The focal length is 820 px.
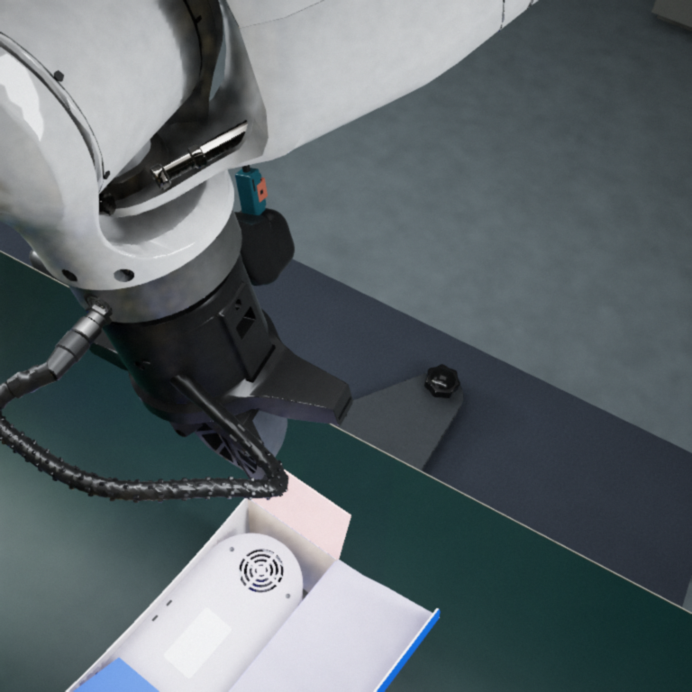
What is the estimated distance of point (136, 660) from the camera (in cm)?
48.9

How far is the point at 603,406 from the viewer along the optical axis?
163.6 cm

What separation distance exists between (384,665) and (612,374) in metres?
1.33

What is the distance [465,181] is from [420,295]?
370 mm

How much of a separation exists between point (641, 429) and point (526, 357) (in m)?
0.26

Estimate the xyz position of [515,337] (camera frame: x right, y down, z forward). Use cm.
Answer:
(35.3, -1.8, 171.1)

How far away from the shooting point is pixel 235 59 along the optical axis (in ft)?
0.99

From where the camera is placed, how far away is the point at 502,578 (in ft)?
2.08

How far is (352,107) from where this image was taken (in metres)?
0.28

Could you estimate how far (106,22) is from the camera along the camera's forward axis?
9.94 inches

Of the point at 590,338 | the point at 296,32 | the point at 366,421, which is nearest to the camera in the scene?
the point at 296,32

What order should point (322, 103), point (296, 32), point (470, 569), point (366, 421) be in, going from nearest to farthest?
point (296, 32) < point (322, 103) < point (470, 569) < point (366, 421)

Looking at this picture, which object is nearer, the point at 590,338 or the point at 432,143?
the point at 590,338

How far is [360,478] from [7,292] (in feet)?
1.18

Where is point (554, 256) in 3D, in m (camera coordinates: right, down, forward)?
(0.468, -0.201, 1.848)

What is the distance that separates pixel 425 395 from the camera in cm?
155.2

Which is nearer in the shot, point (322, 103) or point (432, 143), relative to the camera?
point (322, 103)

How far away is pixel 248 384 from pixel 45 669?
1.058ft

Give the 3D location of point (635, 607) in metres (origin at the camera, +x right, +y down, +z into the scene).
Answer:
(0.222, 0.200, 0.629)

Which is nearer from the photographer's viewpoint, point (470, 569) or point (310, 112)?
point (310, 112)

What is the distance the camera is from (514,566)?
63.9 centimetres

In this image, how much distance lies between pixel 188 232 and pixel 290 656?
11.27 inches

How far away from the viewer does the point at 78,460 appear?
654 mm
